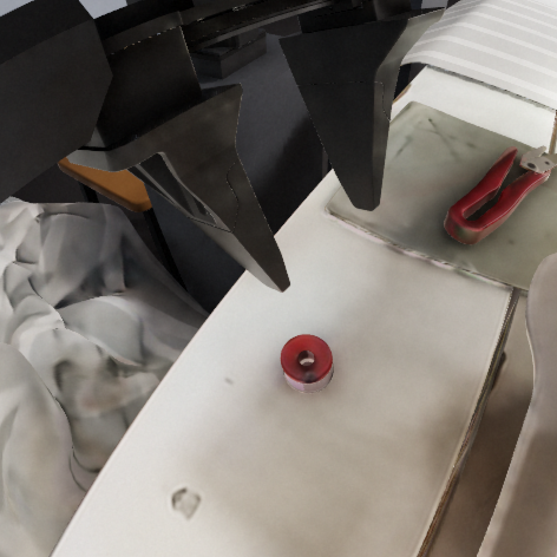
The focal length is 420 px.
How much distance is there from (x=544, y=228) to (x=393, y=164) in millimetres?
94

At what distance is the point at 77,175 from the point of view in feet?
2.395

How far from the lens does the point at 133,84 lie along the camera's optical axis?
73mm

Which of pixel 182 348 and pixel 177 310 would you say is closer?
pixel 182 348

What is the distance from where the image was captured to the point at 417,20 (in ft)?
0.344

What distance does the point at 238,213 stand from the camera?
4.29 inches

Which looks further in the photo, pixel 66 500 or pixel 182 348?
pixel 182 348

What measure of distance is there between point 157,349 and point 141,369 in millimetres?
50

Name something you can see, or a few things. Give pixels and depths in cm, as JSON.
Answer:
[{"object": "red thread spool", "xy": [316, 351], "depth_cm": 16.2}]

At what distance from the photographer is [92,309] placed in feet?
1.214

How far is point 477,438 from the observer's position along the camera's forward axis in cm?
13.9

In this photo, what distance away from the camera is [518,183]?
0.204 m

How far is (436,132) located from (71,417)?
0.321 meters

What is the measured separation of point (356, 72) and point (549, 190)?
0.160 metres

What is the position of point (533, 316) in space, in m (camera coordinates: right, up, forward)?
(0.069, -0.011, 0.099)

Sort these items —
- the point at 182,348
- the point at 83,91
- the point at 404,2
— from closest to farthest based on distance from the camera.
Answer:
the point at 83,91 → the point at 404,2 → the point at 182,348

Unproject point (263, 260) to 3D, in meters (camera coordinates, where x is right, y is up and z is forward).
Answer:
(-0.004, 0.005, 0.123)

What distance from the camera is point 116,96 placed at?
72mm
